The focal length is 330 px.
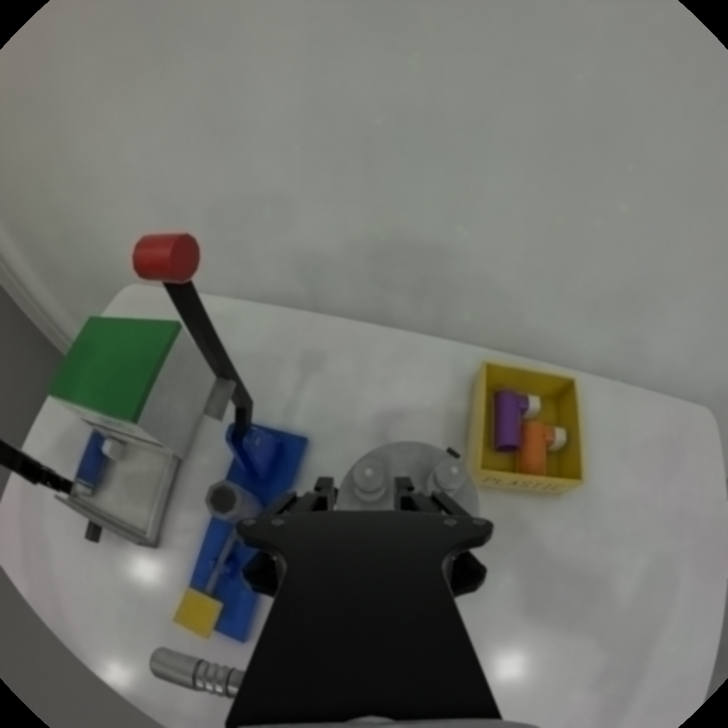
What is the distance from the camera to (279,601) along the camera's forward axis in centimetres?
6.1

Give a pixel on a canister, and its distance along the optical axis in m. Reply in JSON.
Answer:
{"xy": [450, 480], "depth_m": 0.190}

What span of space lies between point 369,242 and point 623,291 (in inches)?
11.74

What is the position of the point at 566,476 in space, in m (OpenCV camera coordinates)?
(0.223, 0.124, 0.304)

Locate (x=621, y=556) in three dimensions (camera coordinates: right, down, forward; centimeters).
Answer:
(30.3, 22.6, 26.0)

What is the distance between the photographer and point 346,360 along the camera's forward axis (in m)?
0.42

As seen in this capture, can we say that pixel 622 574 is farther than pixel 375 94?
Yes

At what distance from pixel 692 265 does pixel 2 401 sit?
2.14 m

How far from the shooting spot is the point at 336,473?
343mm

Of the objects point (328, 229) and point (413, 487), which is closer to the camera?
point (413, 487)

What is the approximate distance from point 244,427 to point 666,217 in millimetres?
445

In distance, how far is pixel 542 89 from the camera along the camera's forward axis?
0.549ft

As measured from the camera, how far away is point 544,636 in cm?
22.5

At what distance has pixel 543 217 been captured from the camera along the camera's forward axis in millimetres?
262

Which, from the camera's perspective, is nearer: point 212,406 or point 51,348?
point 212,406

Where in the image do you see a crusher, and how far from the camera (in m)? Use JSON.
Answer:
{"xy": [217, 596], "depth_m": 0.255}

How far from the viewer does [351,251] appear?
0.37 m

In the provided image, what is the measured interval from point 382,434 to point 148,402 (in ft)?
0.83

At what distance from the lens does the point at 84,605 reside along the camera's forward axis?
0.752 feet
